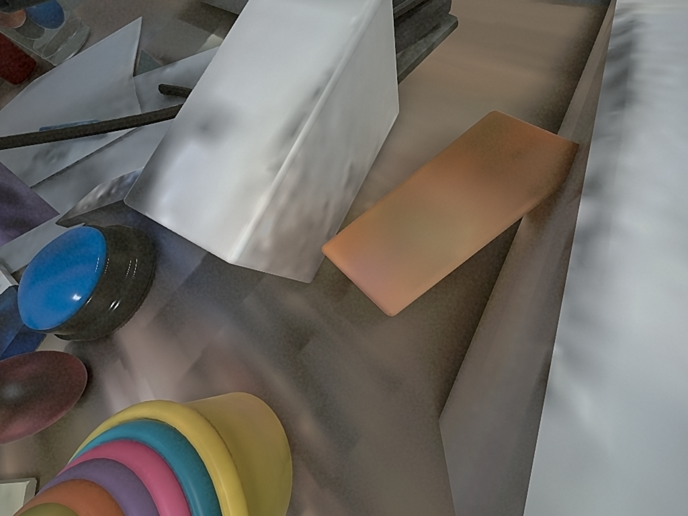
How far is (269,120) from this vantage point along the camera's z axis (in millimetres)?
79

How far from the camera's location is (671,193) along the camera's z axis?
0.172ft

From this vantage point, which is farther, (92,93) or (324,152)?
(92,93)

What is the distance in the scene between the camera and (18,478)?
0.142 m

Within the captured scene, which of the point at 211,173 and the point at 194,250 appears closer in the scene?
the point at 211,173

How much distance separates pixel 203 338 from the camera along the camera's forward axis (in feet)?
0.440

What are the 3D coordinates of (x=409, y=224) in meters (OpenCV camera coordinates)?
(0.024, -0.012, 0.079)

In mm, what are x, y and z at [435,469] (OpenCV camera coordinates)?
(38, 88, 90)

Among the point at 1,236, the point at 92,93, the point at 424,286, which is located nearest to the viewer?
the point at 424,286

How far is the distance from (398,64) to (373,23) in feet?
0.266

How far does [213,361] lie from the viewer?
0.421 feet

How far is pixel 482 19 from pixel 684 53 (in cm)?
11.6

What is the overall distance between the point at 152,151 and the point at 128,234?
91 mm

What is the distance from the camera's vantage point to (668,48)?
0.077 meters

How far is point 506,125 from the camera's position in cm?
8.0

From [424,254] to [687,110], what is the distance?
3.35 inches

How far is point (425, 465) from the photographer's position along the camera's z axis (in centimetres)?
9.1

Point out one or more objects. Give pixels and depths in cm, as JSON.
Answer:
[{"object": "blue button", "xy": [70, 275], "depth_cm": 13.0}, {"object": "orange-brown brick", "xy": [441, 195], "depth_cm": 7.9}, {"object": "white box", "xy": [277, 70], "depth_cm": 8.4}]
